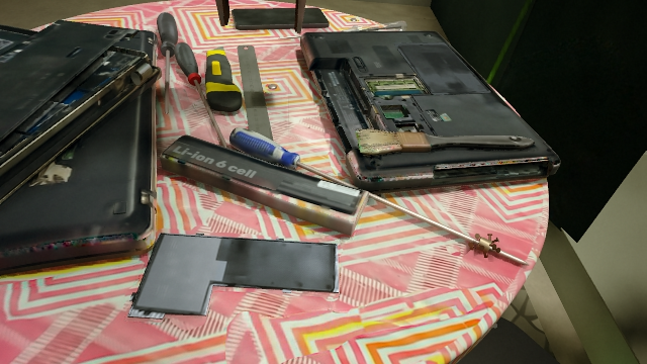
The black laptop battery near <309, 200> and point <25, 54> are 36.3 centimeters apart.
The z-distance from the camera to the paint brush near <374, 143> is 42.8 centimeters.
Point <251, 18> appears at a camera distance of 71.7 centimeters.
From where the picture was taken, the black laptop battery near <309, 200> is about 38.7 centimeters away.
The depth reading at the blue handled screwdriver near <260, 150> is 44.2 centimeters.
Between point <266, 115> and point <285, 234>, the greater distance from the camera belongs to point <266, 115>.
